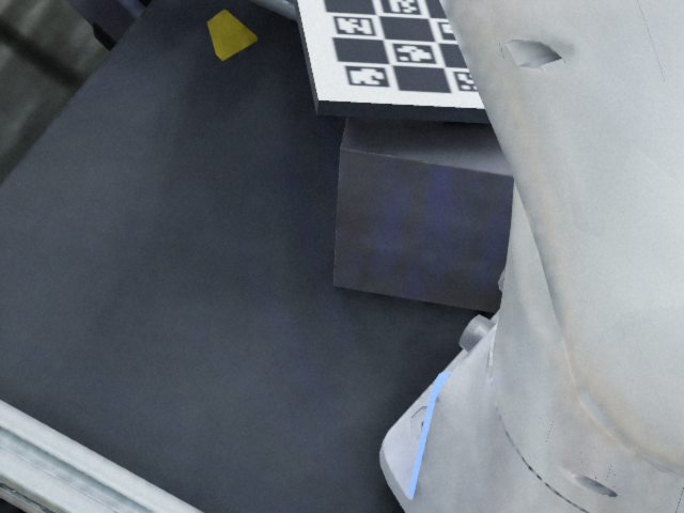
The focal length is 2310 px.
| 3D dist pixel x=65, y=126 to pixel x=554, y=493 | 34 cm |
| camera depth of pixel x=65, y=126 | 96 cm |
| sensor-to-pixel x=441, y=508 distance | 80 cm |
| depth at pixel x=352, y=481 | 88 cm |
| spatial distance pixel x=353, y=151 to pixel x=167, y=511 | 15 cm |
| pixel x=268, y=324 depth | 91 cm |
